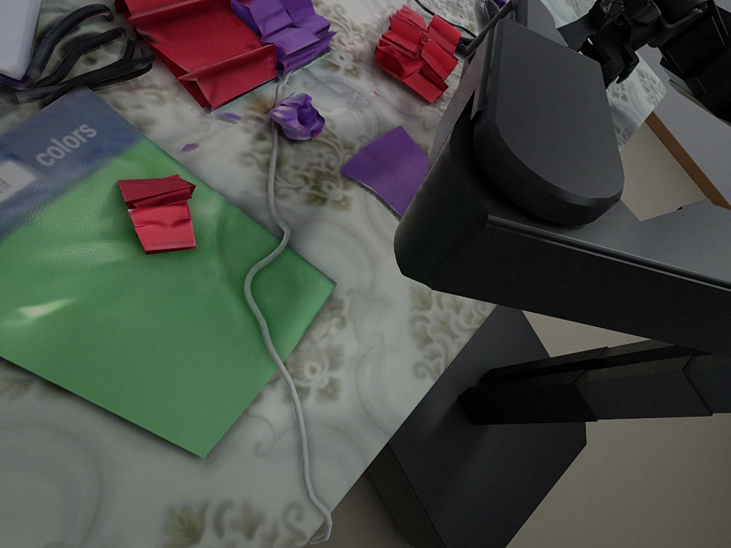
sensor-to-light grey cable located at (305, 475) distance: 36 centimeters
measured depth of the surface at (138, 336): 33 centimeters
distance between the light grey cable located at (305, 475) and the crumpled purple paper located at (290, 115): 37 centimeters
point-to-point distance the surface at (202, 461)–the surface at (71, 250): 20 centimeters
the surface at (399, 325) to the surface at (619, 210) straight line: 27 centimeters
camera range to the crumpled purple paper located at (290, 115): 45 centimeters
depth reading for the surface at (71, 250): 33 centimeters
